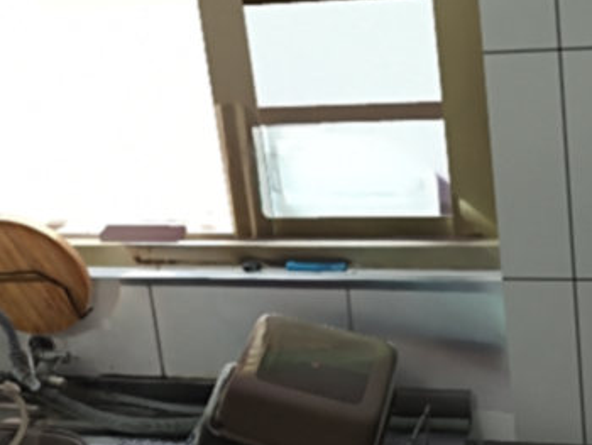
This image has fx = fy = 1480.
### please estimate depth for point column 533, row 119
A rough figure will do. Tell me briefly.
The depth is 2.0m.

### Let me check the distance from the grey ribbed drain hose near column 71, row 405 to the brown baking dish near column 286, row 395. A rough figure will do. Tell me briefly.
Somewhere around 0.5m.

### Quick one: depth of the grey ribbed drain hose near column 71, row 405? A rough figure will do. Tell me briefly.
It's roughly 2.4m from the lens.

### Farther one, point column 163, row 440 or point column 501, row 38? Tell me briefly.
Point column 163, row 440 is deeper.

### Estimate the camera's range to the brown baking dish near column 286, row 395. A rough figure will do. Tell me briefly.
Its depth is about 2.0m.

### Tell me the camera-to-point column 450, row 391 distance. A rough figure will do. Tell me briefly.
Looks like 2.2m.

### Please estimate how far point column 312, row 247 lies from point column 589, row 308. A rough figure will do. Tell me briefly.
Around 0.4m, point to point.

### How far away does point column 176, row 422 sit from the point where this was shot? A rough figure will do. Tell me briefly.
That's 2.3m.

